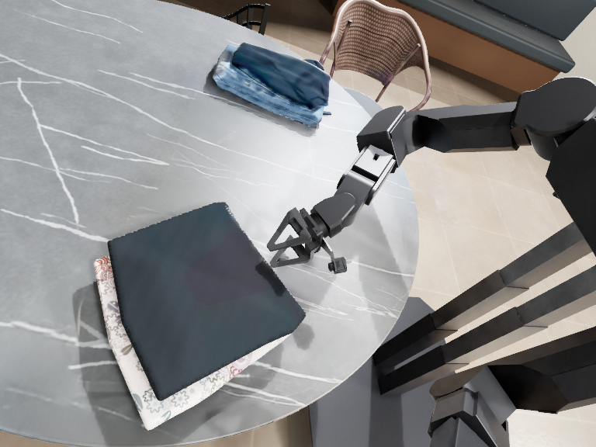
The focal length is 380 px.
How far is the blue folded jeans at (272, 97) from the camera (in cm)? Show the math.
Physical size ≈ 34.0 cm
Opposite edges: (218, 60), (318, 128)
Size in the image = √((318 - 218)² + (128 - 60)²) = 121 px
Depth = focal length · physical size / size in the image = 380 · 34.0 / 121 = 106.8 cm
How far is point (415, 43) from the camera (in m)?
1.879
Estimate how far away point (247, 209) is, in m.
0.878
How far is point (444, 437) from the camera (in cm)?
55.3
